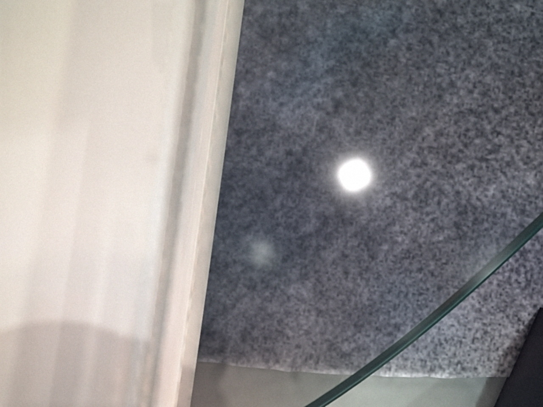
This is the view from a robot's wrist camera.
**Question:** Is point (198,269) further back in the scene than point (44,8)?
**Answer:** no

**Question:** Length of the straight line joining point (198,269) and point (208,72) (cm)? Leave out the unit.
**Answer:** 5.9

**Question:** From point (113,352), how far is point (171,65) (cm)? Leave out the unit.
**Answer:** 9.8

